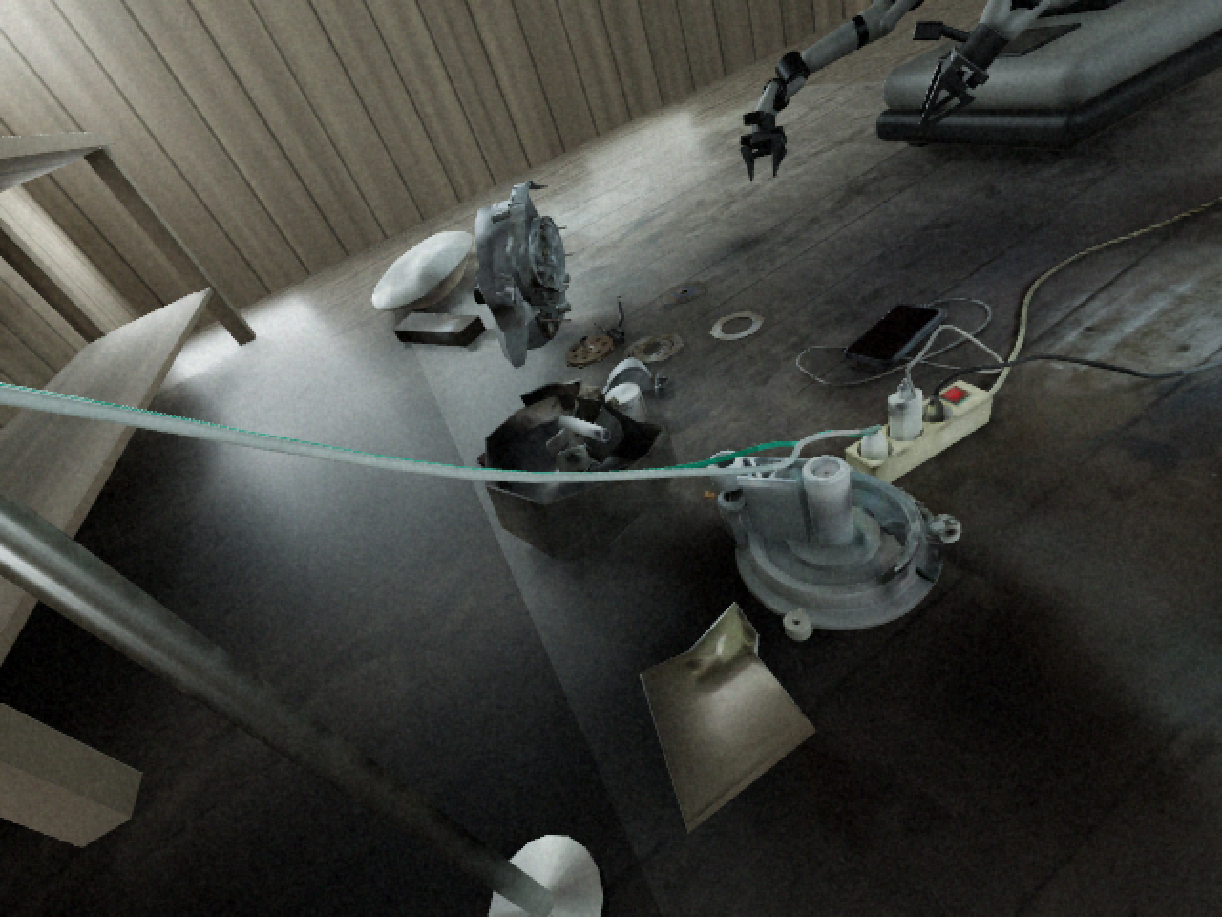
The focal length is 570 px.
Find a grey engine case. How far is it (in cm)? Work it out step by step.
Location: (789, 528)
Edges: (737, 562), (956, 518)
Apparent span = √((956 - 737)² + (562 - 518)²) = 223 px
True span ≈ 21.4 cm
Depth = focal length · true span / apparent span = 570 · 21.4 / 223 = 54.7 cm
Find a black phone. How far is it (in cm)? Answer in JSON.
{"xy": [894, 341], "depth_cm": 86.0}
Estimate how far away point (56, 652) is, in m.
1.00
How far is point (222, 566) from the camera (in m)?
1.03
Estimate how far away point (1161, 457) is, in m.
0.60
